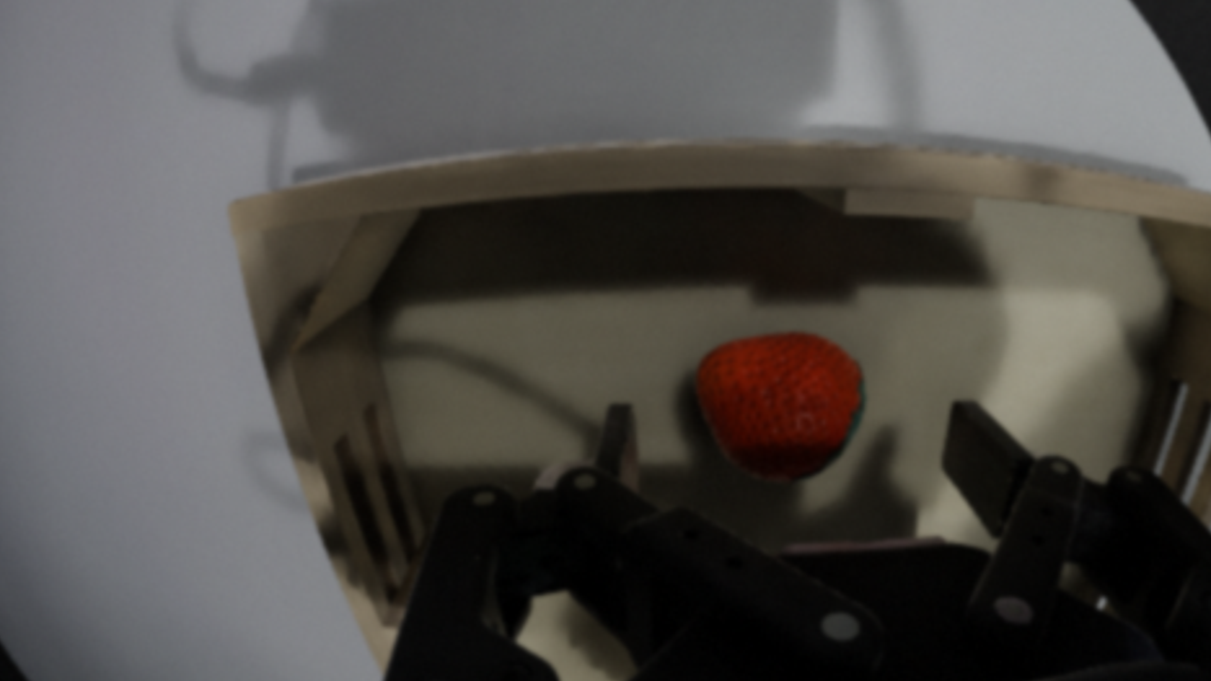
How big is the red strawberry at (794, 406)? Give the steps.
Real size ≈ 4.3 cm
Opposite edges: (705, 419), (866, 396)
Size in pixels = √((866 - 705)² + (419 - 396)²) = 163 px
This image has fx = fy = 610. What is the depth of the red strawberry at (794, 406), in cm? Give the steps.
Depth = focal length · real size / size in pixels = 610 · 4.3 / 163 = 16.1 cm
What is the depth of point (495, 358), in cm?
18.1
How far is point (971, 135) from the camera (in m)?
0.157
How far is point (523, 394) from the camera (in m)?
0.186
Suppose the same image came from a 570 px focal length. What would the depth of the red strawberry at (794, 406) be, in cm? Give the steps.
Depth = focal length · real size / size in pixels = 570 · 4.3 / 163 = 15.0 cm
